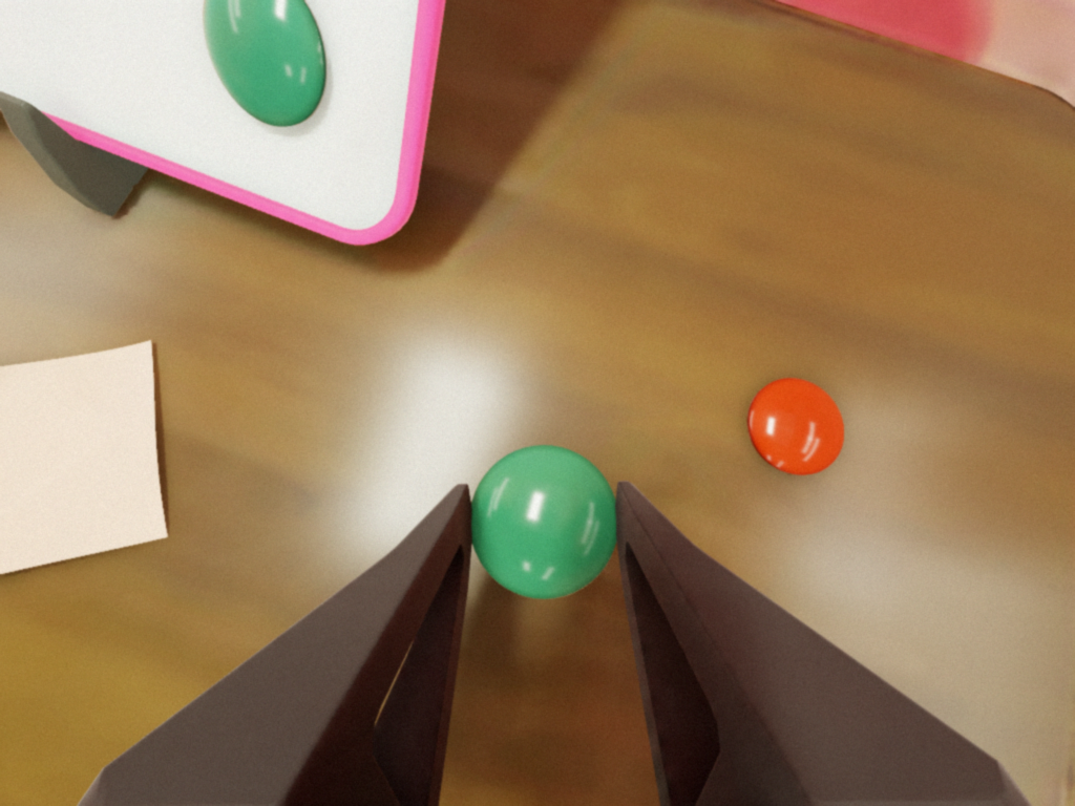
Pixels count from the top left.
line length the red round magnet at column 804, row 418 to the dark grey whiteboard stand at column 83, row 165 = 11 in
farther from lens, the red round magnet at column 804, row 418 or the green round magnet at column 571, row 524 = the red round magnet
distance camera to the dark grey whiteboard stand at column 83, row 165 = 6 in
